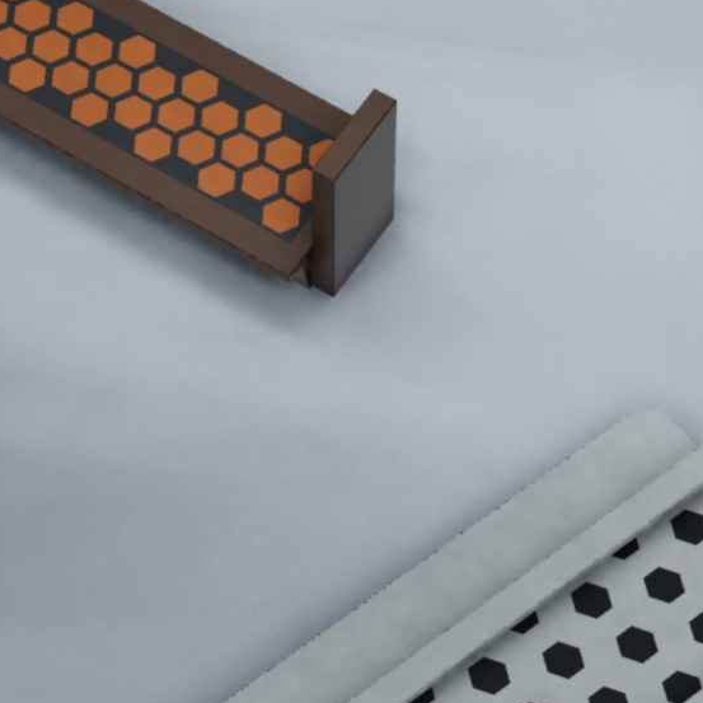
Distance from the spot at pixel <129, 52> to the spot at pixel <572, 694>? Measure in cm. about 16.3 centimetres
From this vantage point, how far off is the spot at pixel <376, 183>? Measure in cm. about 77.7 centimetres
Estimate the true distance between the spot at pixel <127, 470> and the spot at pixel <582, 5>. Measure in cm. about 14.0 centimetres
